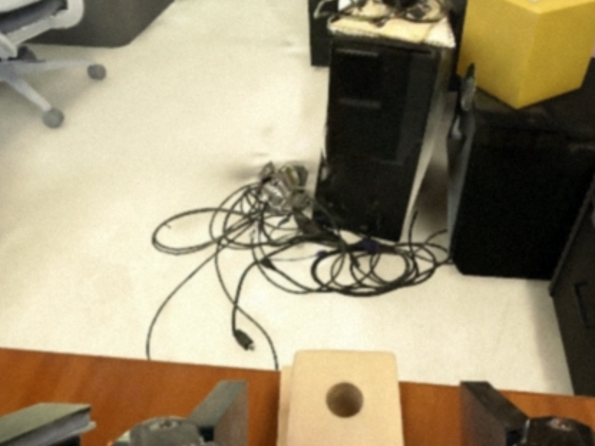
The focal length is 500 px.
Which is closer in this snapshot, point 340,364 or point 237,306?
point 340,364

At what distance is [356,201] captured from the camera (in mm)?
1249

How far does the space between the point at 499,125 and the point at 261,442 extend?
35.26 inches

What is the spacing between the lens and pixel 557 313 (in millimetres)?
1072

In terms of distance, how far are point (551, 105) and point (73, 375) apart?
102.6 cm

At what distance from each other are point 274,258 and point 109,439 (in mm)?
1083

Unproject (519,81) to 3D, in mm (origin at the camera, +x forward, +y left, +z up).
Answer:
(935, -430, 274)

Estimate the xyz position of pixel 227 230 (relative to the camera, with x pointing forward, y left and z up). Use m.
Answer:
(1.356, 0.183, -0.019)

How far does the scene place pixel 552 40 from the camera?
2.948 feet

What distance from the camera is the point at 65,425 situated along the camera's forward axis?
0.09 meters

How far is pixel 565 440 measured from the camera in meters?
0.08

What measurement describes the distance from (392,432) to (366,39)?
0.97 meters

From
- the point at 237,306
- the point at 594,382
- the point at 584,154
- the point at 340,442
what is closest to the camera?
the point at 340,442

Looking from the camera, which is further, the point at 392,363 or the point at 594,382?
the point at 594,382

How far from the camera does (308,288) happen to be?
1186 millimetres

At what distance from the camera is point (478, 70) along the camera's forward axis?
3.378ft

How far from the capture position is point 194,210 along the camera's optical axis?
141.4cm

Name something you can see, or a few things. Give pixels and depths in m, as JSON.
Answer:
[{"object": "yellow cube", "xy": [544, 19], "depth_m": 0.858}, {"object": "black computer", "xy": [419, 46], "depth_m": 0.954}]
